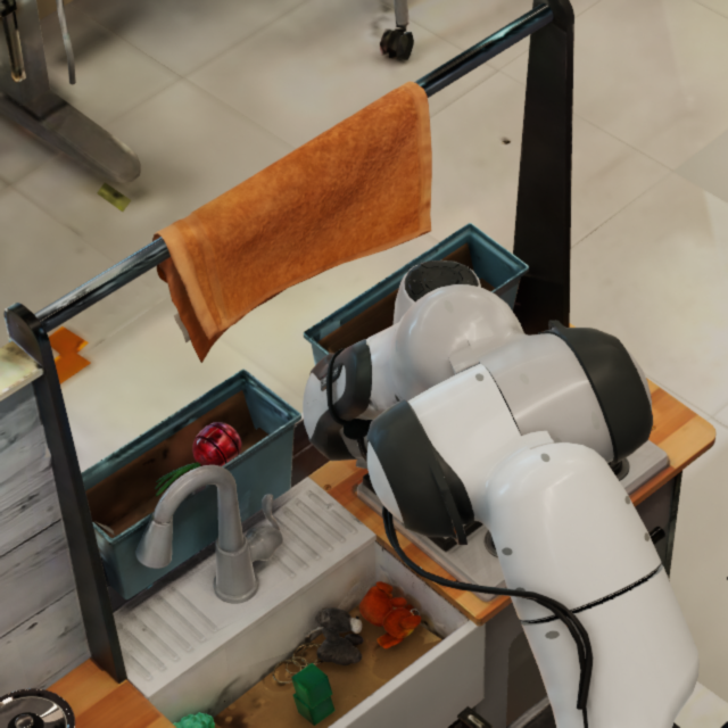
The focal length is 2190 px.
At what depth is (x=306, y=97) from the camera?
12.764ft

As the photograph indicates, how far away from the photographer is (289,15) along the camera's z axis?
13.307 feet

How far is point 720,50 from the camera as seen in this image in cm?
395.7

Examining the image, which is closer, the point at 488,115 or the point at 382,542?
the point at 382,542

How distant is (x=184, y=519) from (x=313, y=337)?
26.8 centimetres

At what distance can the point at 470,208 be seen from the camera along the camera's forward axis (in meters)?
3.678

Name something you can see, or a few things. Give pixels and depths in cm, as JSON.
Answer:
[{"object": "red toy", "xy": [222, 444], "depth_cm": 233.2}, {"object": "gray faucet", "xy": [232, 586], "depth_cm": 237.6}, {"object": "orange toy", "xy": [380, 610], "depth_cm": 244.7}, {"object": "tap", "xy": [229, 515], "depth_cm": 230.4}, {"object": "gray toy", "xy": [336, 621], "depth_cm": 244.2}, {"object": "green block", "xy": [312, 681], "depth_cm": 235.3}]

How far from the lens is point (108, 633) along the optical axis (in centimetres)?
226.2

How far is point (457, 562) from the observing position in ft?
7.893

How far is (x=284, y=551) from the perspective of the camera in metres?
2.444

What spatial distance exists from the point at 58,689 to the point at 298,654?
0.293 meters

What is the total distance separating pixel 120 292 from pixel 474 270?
1109mm

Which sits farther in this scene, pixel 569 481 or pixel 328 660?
pixel 328 660

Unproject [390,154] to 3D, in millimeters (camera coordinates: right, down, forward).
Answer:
(27, -209, 2188)

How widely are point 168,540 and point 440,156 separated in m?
1.648

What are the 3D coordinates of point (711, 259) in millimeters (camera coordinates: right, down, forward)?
(568, -170, 3580)

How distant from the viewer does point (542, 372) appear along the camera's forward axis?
63.53 inches

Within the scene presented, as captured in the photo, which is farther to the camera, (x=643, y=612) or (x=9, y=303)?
(x=9, y=303)
